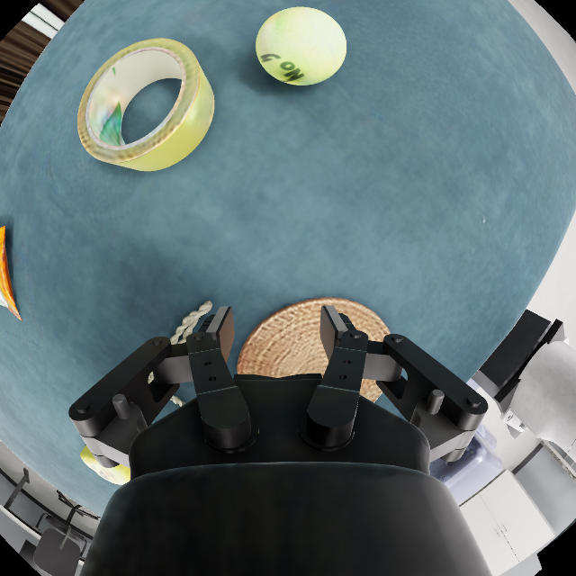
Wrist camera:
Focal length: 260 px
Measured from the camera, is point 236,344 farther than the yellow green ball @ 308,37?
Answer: yep
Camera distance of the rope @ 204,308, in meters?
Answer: 0.211m
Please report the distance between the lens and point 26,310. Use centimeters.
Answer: 20.6cm
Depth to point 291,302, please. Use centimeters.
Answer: 22.1cm
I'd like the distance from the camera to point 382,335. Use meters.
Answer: 0.230m
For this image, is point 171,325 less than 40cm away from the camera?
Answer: yep
